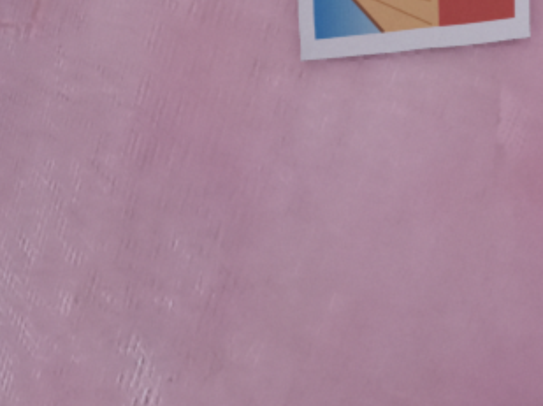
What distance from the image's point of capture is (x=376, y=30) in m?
0.322

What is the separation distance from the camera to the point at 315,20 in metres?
0.333

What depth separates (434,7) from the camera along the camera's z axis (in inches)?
12.32

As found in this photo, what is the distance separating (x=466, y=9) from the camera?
0.308 metres
